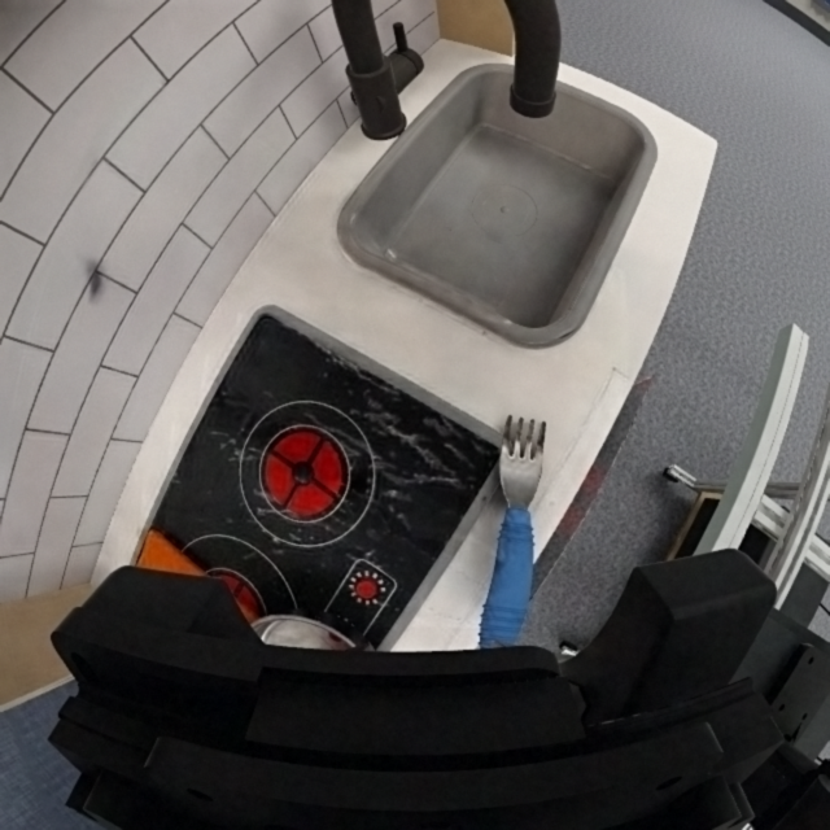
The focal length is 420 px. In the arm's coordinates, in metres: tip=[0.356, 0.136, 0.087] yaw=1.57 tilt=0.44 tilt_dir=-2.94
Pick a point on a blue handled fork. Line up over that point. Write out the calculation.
Blue handled fork: pixel (505, 604)
Spot straight below the gripper: (444, 582)
Error right in the image ≈ 0.033 m
Error up in the image ≈ -0.002 m
Image right, in the arm's axes = (cos(yaw), sin(yaw)) = (cos(1.57), sin(1.57)) = (0.001, 1.000)
Image up, in the arm's axes = (-sin(yaw), cos(yaw)) = (-1.000, 0.001)
Move = error right × image right + error up × image up = 0.033 × (0.001, 1.000) + (-0.002) × (-1.000, 0.001) = (0.002, 0.033) m
New position = tip + move = (0.356, 0.136) + (0.002, 0.033) = (0.358, 0.169) m
Length of the move = √(0.002² + 0.033²) = 0.033 m
Already lined up (within 0.02 m)? 0.033 ≥ 0.02, so no
